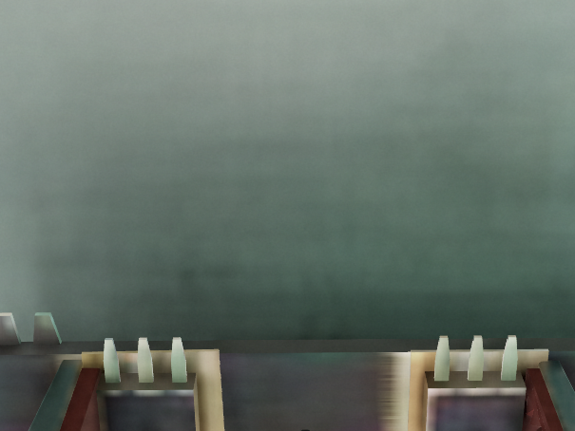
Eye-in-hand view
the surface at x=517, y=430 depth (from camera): 6.4 inches
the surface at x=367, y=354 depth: 6.4 inches
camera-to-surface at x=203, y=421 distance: 6.6 inches
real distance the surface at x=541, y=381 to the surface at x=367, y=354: 1.1 inches
